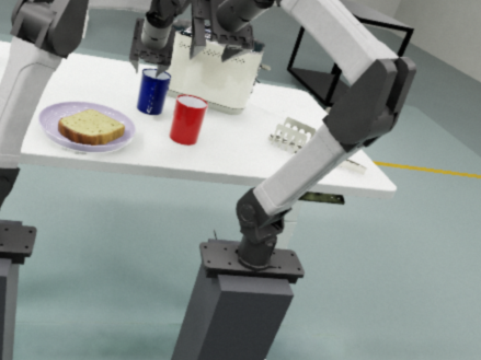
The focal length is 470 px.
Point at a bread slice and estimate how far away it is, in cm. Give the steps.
Position in the image: (82, 127)
Endpoints: (58, 127), (124, 127)
Size in pixels = 124 - 58 = 66 px
Actual size ≈ 13.4 cm
Depth = focal length · actual size / size in pixels = 470 · 13.4 / 66 = 95.4 cm
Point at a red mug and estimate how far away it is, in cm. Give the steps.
Position in the image: (185, 115)
Endpoints: (181, 144), (193, 95)
Size in pixels = √((193 - 181)² + (144 - 95)²) = 50 px
Actual size ≈ 11.6 cm
Depth = focal length · actual size / size in pixels = 470 · 11.6 / 50 = 109.0 cm
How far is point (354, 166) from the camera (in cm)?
111.6
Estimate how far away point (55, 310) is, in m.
1.55
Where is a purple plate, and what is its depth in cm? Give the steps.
Position in the image: (48, 129)
Endpoints: (39, 127), (135, 127)
Size in pixels = 135 - 39 = 96 px
Actual size ≈ 20.1 cm
Depth = focal length · actual size / size in pixels = 470 · 20.1 / 96 = 98.4 cm
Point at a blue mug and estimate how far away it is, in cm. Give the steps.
Position in the image: (153, 93)
Endpoints: (139, 88), (166, 95)
Size in pixels = √((166 - 139)² + (95 - 88)²) = 28 px
Actual size ≈ 6.7 cm
Depth = focal length · actual size / size in pixels = 470 · 6.7 / 28 = 112.5 cm
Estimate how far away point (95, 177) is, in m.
2.27
